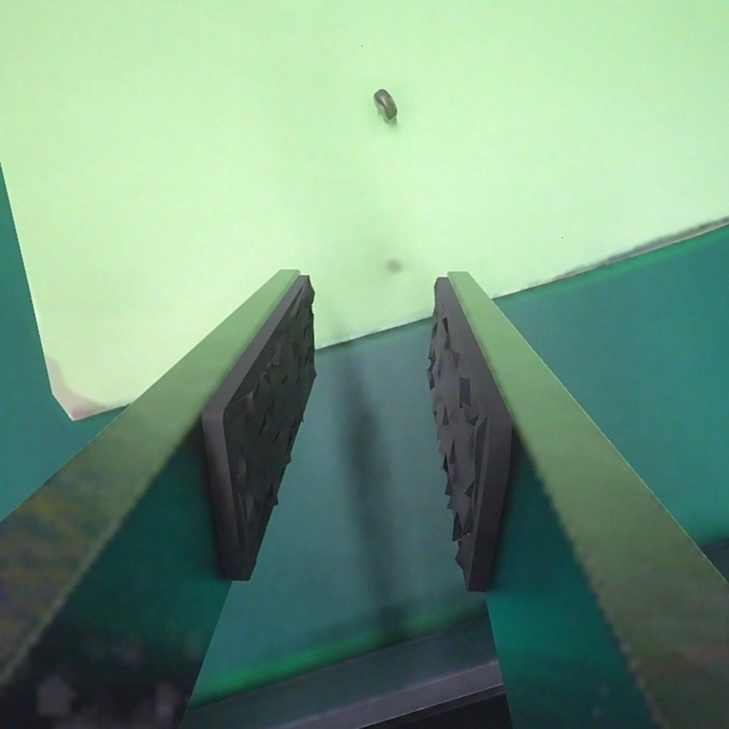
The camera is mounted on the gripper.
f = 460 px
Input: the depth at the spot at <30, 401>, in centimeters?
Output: 15.5 centimeters or so.
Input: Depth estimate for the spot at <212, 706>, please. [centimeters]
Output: Its depth is about 14.3 centimeters.
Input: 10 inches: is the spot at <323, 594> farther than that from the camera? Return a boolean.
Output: false
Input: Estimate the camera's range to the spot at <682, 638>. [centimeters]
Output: Roughly 2.2 centimeters.
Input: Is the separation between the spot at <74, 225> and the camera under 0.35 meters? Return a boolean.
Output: true
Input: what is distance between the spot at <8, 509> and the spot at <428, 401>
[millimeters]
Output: My estimate is 144 millimeters.
